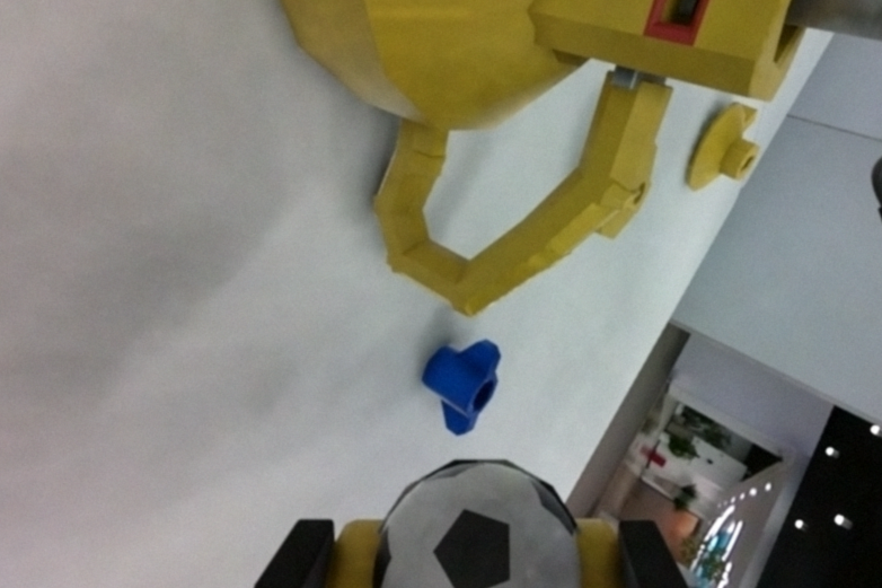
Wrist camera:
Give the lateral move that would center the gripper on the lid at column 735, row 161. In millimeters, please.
Right by 184 millimeters.
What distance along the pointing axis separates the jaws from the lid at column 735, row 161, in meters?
0.303 meters.
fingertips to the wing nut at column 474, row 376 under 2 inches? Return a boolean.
False
